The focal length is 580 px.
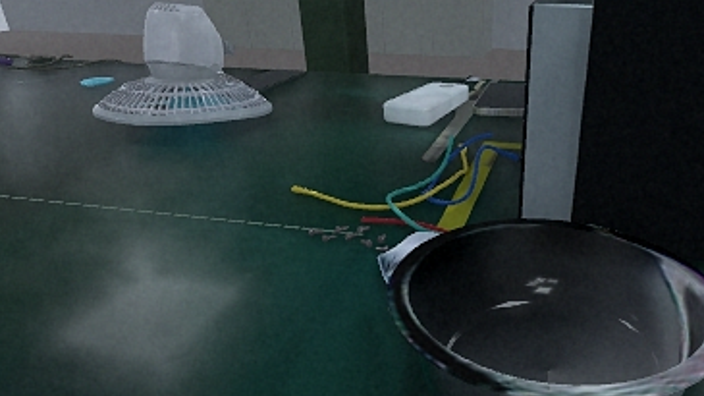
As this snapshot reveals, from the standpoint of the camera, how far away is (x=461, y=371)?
0.794 ft

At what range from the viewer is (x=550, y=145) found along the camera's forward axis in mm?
457

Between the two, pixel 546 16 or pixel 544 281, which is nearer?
pixel 544 281

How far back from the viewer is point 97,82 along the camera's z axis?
1115mm

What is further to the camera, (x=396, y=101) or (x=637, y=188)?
(x=396, y=101)

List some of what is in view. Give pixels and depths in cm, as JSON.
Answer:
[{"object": "bowl", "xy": [523, 331], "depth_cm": 35.6}, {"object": "white power bank", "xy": [402, 107], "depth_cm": 78.7}, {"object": "white fan", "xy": [191, 56], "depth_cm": 80.9}]

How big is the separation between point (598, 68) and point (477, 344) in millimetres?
205

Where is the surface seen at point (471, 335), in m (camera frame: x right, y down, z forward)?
(0.078, 0.088, 0.358)

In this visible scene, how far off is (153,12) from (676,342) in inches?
28.75

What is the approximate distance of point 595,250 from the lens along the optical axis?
357 millimetres

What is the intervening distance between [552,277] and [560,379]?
0.082 m

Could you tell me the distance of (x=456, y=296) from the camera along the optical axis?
0.365 meters

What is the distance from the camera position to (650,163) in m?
0.392

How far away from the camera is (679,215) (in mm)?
399

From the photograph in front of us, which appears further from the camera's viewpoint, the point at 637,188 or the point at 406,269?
the point at 637,188

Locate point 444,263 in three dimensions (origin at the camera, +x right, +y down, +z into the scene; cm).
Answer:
(6.0, 4.2, 35.6)

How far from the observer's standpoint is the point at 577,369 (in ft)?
1.041

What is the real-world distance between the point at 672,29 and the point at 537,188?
0.537 ft
